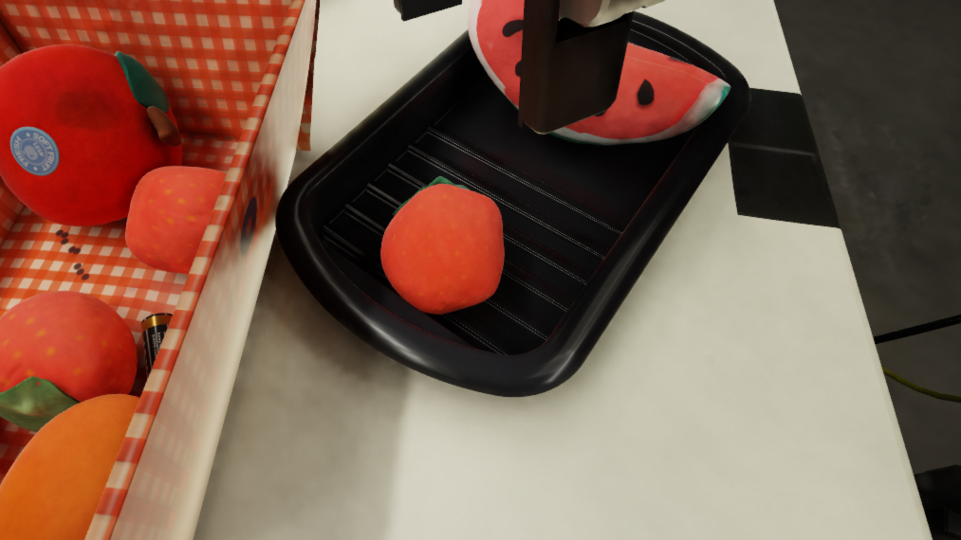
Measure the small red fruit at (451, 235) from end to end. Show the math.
Real size ≈ 5.4 cm
Edge pixels: (418, 309), (471, 191)
Apparent size = sqrt((471 - 418)^2 + (309 - 191)^2) = 129 px
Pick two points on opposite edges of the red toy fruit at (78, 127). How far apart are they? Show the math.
Real size ≈ 7.9 cm
Edge pixels: (11, 192), (143, 65)
Apparent size = sqrt((143 - 11)^2 + (192 - 65)^2) = 183 px
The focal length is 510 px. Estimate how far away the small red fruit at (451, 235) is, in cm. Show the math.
Depth = focal length * real size / apparent size = 510 * 5.4 / 129 = 21.3 cm
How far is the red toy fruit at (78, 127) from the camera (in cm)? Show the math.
Depth = focal length * real size / apparent size = 510 * 7.9 / 183 = 22.0 cm
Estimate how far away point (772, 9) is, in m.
0.35
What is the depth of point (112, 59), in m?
0.23
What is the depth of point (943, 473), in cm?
29.2
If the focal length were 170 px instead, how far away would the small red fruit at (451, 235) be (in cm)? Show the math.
Depth = focal length * real size / apparent size = 170 * 5.4 / 129 = 7.1 cm
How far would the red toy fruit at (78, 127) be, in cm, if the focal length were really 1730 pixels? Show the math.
Depth = focal length * real size / apparent size = 1730 * 7.9 / 183 = 74.7 cm
